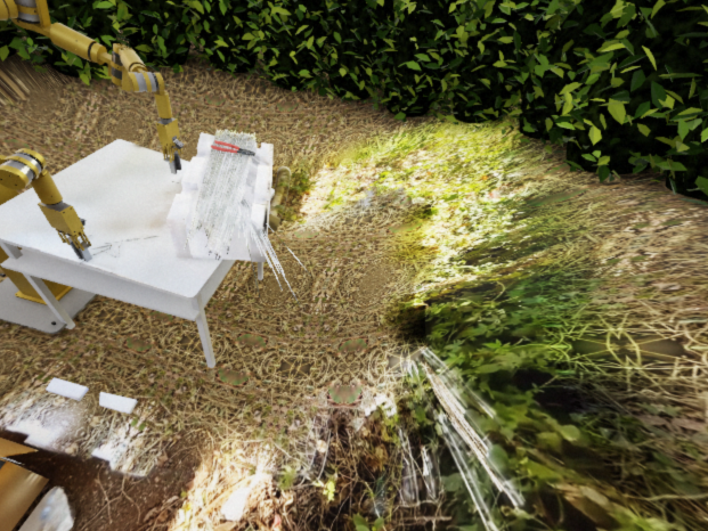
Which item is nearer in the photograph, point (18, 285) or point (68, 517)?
point (68, 517)

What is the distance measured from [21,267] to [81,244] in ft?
1.402

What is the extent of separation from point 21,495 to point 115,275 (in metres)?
0.809

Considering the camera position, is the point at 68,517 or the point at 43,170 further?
the point at 68,517

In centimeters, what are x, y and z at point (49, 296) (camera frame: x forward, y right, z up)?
(142.6, -144.9, -14.4)

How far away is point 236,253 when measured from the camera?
4.085 ft

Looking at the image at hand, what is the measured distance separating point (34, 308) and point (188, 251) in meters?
1.101

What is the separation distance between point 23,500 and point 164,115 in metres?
1.486

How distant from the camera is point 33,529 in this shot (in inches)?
42.81

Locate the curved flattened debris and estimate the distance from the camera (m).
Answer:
(59,522), 1.115 m

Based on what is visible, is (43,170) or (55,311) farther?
(55,311)

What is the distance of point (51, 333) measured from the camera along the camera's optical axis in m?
1.522

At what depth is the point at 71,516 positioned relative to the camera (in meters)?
1.134

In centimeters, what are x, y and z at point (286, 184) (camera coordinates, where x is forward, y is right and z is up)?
(282.7, -70.8, 72.8)

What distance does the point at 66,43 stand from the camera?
1.208m

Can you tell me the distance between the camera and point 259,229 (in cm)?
117.5

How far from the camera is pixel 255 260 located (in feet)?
4.228

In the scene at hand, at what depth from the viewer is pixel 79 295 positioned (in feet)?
5.490
